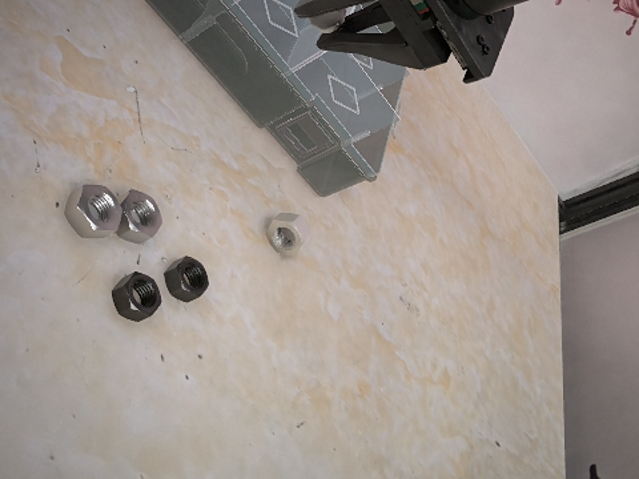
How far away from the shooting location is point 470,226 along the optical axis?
0.770 m

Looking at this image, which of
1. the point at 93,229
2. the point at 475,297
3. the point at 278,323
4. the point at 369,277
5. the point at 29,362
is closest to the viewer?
the point at 29,362

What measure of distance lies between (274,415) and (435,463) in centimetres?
16.7

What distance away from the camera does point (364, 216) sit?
620mm

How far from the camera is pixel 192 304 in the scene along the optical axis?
44.3 cm

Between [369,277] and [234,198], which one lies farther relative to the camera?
[369,277]

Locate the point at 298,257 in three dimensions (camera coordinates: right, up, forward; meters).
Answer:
(-0.013, -0.012, 0.534)

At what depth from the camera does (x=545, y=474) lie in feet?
2.320

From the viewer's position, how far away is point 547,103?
1.022 meters

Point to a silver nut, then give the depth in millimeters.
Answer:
(148, 228), 420 millimeters

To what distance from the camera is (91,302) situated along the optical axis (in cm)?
39.1

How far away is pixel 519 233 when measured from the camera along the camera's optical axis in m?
0.866

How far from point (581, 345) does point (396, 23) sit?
64.0 centimetres

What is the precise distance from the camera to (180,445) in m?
0.402

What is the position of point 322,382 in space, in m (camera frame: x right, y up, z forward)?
(0.002, -0.088, 0.507)

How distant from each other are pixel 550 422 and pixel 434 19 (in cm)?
47.5

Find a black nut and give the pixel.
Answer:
(187, 296)

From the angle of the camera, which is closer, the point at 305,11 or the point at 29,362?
the point at 29,362

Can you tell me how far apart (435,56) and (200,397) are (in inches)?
8.36
